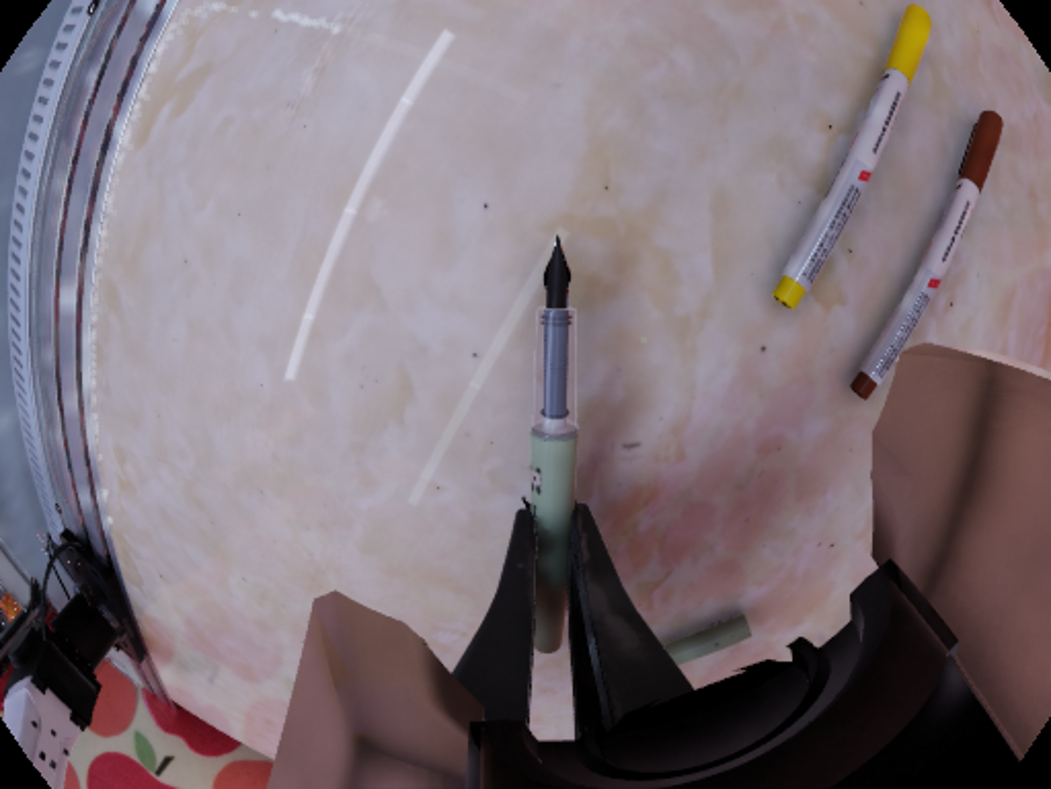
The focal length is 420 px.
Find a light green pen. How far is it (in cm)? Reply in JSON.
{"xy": [553, 364], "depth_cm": 9.3}
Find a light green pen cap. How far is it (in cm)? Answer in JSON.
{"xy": [733, 625], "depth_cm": 16.3}
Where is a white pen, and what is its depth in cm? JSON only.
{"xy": [799, 274], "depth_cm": 10.3}
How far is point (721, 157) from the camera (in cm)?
10.1
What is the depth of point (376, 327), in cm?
12.6
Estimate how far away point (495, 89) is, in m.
0.10
